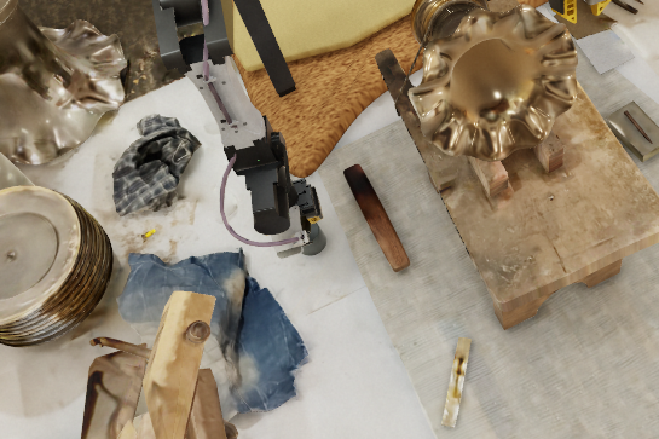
(1) Verify: width of the grey brown rectangular block at (658,136) > 0.05 m?
Solution: yes
(2) In this image, which is closer: the checked cloth at (150,183) or the metallic fluted vase at (496,86)?
Solution: the metallic fluted vase
(3) I'd like to know the distance between the checked cloth at (150,183) and the curved reddish-brown bar at (382,223). Answer in m.
Solution: ~0.51 m
